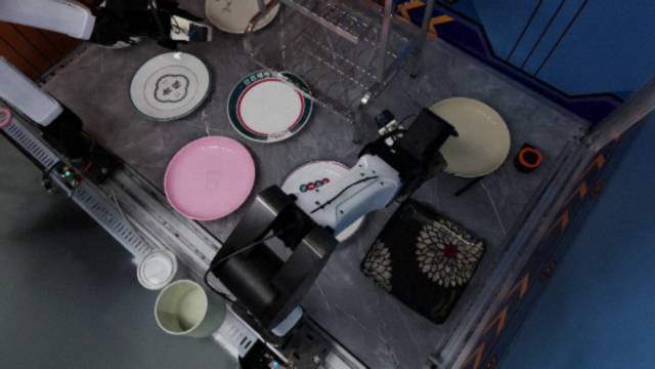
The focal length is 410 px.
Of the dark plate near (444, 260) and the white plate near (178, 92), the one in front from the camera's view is the dark plate.
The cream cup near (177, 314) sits 798 mm from the camera.
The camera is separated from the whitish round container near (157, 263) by 779 mm.
